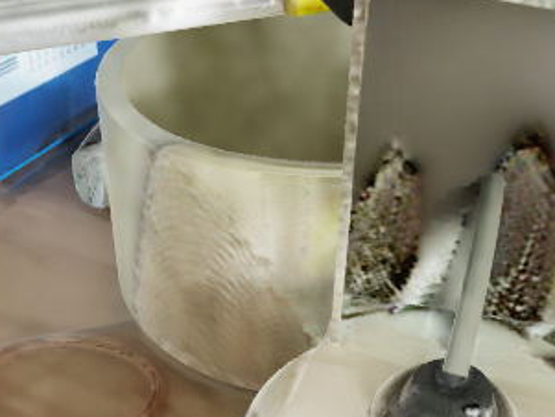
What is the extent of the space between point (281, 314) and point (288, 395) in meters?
0.039

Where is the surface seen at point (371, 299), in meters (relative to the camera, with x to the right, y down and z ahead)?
(0.014, 0.013, 0.126)

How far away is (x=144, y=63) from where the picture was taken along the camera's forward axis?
183 mm

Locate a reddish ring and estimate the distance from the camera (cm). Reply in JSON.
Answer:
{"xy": [152, 371], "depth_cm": 16.5}

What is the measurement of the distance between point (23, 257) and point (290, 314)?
77mm

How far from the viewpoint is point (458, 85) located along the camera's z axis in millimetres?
105

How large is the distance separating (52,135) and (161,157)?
0.100 metres

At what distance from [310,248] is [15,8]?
2.32 inches

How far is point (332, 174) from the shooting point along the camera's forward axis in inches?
5.27

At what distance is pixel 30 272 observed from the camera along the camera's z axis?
193 millimetres

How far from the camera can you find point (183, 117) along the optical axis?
0.668ft

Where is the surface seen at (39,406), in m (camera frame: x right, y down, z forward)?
(-0.044, 0.037, 0.161)

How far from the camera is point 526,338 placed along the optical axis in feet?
0.394

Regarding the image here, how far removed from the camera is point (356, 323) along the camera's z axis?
0.122 metres

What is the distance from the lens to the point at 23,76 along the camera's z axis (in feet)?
0.712
